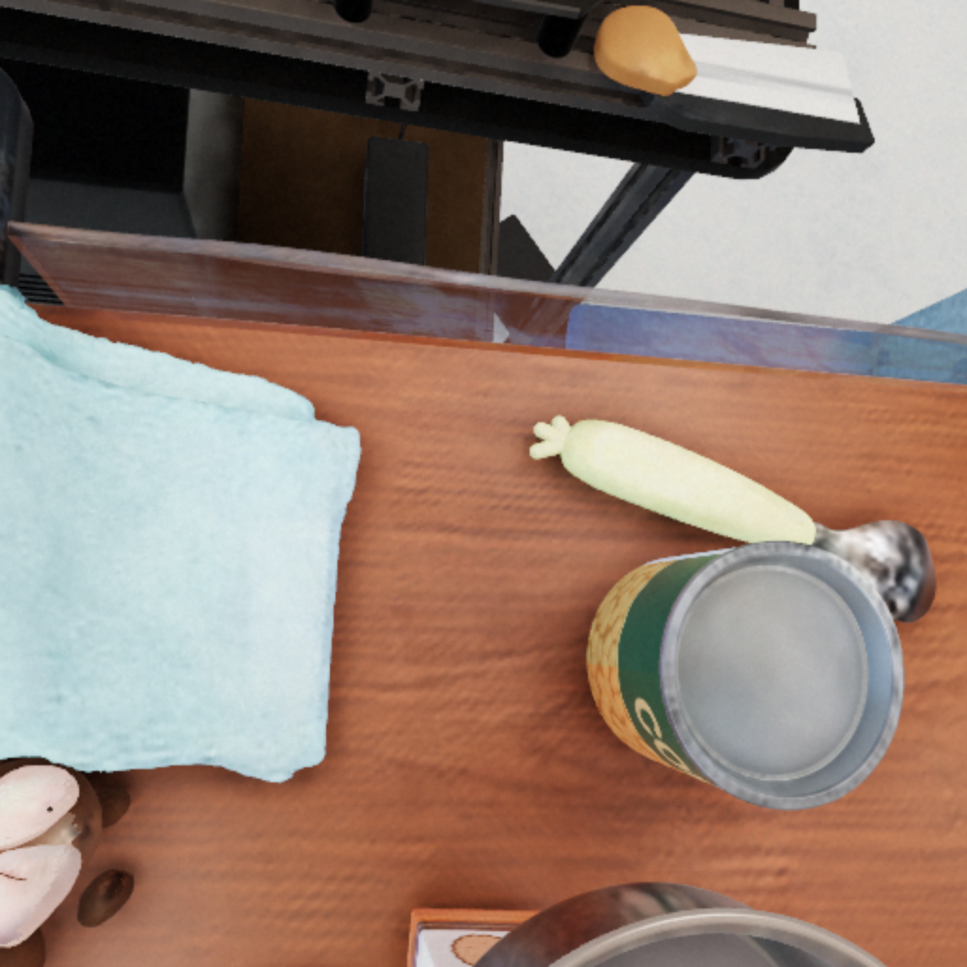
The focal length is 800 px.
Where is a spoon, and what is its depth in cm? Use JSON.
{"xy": [734, 498], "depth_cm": 24.5}
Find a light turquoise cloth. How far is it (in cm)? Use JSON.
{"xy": [153, 609], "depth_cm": 21.1}
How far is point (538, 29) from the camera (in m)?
0.273
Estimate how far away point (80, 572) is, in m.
0.201
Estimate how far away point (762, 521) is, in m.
0.247
